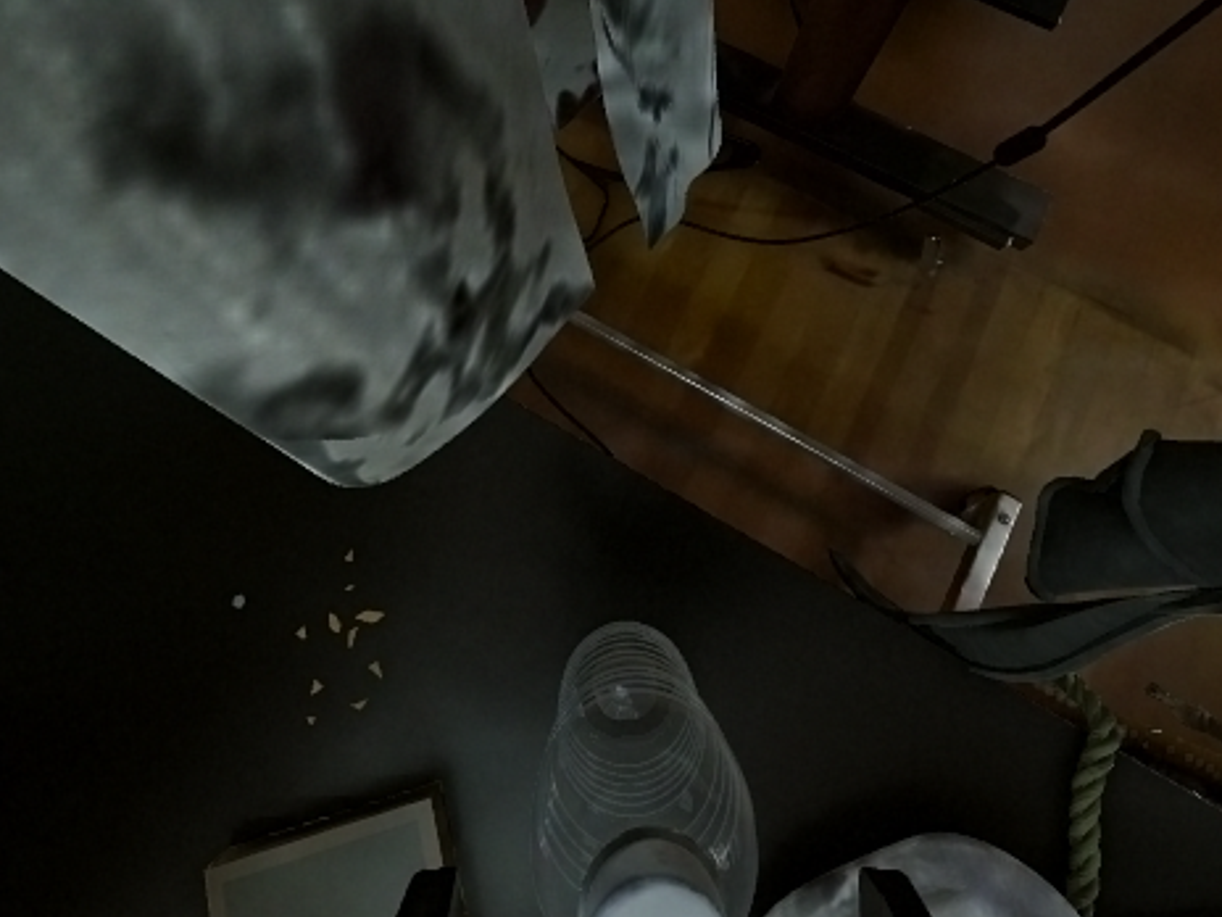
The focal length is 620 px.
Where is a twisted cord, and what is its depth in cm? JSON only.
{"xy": [1081, 870], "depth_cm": 28.5}
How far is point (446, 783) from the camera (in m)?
0.296
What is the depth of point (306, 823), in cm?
29.1
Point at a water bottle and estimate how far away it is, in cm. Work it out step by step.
Location: (612, 736)
Edge pixels: (532, 801), (742, 773)
Size in pixels = √((742 − 532)² + (801 − 773)²) = 212 px
True size ≈ 5.5 cm
Distance from the camera = focal length × true size / size in pixels = 620 × 5.5 / 212 = 16.1 cm
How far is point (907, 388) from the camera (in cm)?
81.0
